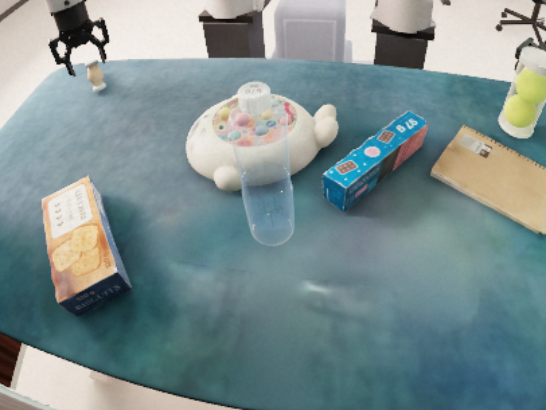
the brown spiral notebook located at 472,161 camera range: 577 mm
Euclidean distance the brown spiral notebook located at 472,161 to the clear water bottle located at 260,194: 382 mm
the cookie box located at 382,153 / the spot at 141,85 distance: 578 mm
